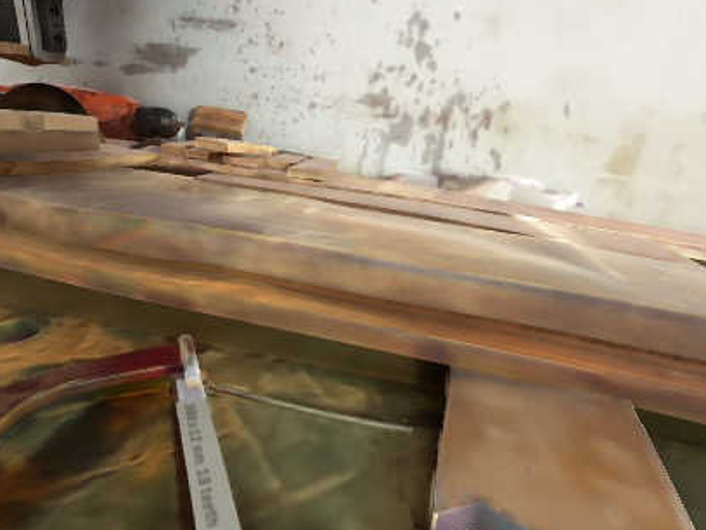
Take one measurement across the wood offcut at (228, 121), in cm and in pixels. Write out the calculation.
Physical size ≈ 7.4 cm
Edges: (194, 116), (247, 125)
Size in pixels = √((247 − 194)² + (125 − 116)²) = 54 px
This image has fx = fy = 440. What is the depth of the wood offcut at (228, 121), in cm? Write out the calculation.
Distance = focal length × physical size / size in pixels = 440 × 7.4 / 54 = 60.3 cm
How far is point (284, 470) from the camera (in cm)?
17.1
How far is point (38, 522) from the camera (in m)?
0.14
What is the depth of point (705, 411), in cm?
19.9
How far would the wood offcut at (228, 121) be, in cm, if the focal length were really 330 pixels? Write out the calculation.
Distance = focal length × physical size / size in pixels = 330 × 7.4 / 54 = 45.2 cm
